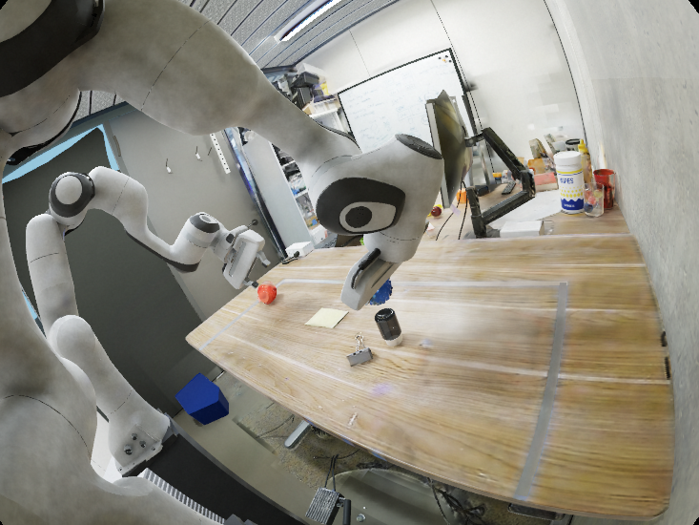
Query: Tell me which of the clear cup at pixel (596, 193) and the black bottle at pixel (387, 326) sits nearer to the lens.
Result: The black bottle is closer.
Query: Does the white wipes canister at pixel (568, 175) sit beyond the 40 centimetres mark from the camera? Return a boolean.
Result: True
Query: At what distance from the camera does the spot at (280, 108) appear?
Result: Its depth is about 33.5 centimetres.
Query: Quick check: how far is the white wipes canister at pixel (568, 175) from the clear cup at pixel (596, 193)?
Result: ~12.2 centimetres
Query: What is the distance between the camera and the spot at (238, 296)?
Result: I'd say 129.0 centimetres.
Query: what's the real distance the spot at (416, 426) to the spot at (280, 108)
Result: Straight line: 51.1 centimetres.
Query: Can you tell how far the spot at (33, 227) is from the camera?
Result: The camera is 38.8 centimetres from the spot at (33, 227).
